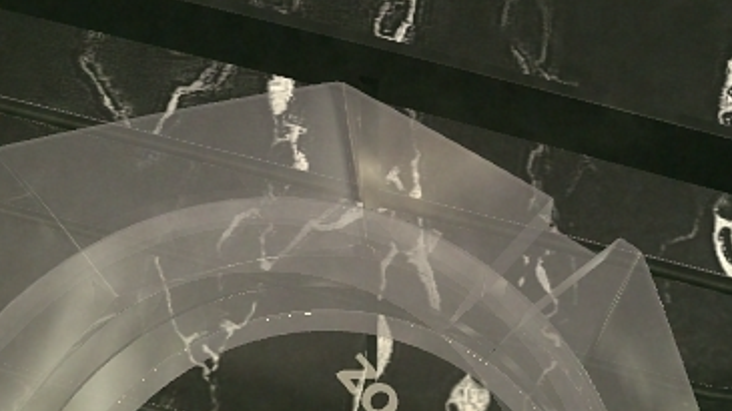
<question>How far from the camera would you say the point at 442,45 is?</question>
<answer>320 millimetres</answer>
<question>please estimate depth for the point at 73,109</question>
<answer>316 millimetres</answer>
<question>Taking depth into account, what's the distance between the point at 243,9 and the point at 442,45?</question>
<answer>183 millimetres</answer>
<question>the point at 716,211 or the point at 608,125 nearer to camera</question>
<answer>the point at 608,125</answer>
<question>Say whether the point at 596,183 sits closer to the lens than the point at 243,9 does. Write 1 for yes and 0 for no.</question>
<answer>0</answer>
